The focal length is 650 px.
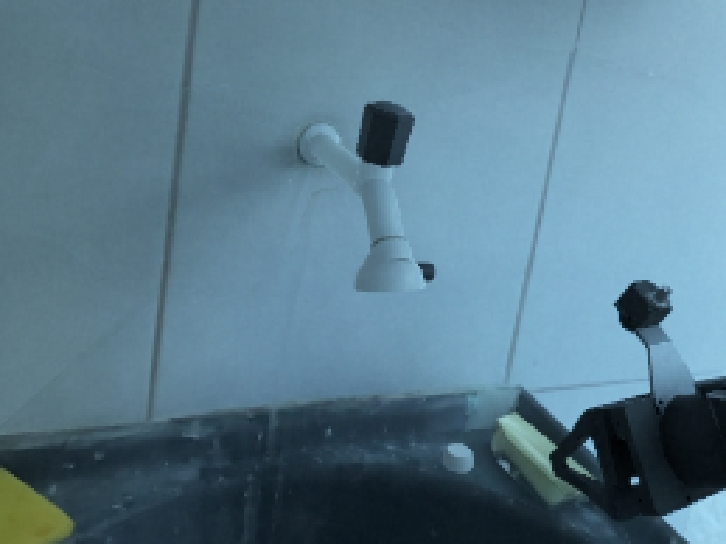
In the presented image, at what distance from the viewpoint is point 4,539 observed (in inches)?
17.09

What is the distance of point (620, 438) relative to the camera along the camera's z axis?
433mm

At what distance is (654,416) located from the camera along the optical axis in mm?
421

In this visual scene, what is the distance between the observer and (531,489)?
54.4 centimetres

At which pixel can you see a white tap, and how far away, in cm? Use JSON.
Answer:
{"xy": [391, 124], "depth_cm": 36.6}

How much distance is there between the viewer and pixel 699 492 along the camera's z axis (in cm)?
42.0

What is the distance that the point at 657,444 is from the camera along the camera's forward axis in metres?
0.415
